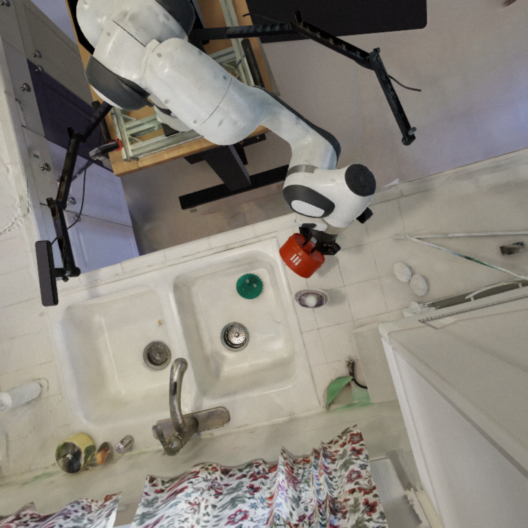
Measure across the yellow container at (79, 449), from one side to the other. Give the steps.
True span: about 10.5 cm
Edges: (65, 440), (85, 464)
Apparent span = sqrt((85 - 65)^2 + (464 - 440)^2) = 31 px
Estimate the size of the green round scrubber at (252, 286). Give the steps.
True span: about 9.8 cm
Edges: (235, 286), (262, 286)
Apparent span = 262 - 235 = 27 px
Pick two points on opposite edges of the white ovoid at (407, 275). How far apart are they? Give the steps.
True span: about 12.5 cm
Edges: (394, 264), (426, 291)
Apparent span = sqrt((426 - 394)^2 + (291 - 264)^2) = 42 px
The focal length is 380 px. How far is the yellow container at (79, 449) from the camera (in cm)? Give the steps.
Distance from the camera = focal length * true span / apparent span = 380 * 10.5 / 31 = 128.7 cm
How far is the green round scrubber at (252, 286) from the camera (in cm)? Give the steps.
Distance from the camera = focal length * true span / apparent span = 380 * 9.8 / 27 = 137.9 cm
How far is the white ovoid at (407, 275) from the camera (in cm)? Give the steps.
Distance from the camera = focal length * true span / apparent span = 380 * 12.5 / 42 = 113.1 cm
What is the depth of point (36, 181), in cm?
141.0
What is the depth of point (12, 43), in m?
1.49
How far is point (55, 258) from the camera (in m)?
1.40
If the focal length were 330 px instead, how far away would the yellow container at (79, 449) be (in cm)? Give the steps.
Distance from the camera = focal length * true span / apparent span = 330 * 10.5 / 31 = 111.8 cm
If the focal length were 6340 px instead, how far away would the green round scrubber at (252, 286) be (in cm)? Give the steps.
Distance from the camera = focal length * true span / apparent span = 6340 * 9.8 / 27 = 2301.2 cm
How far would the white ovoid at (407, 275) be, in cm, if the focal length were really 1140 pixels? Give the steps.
Distance from the camera = focal length * true span / apparent span = 1140 * 12.5 / 42 = 339.3 cm
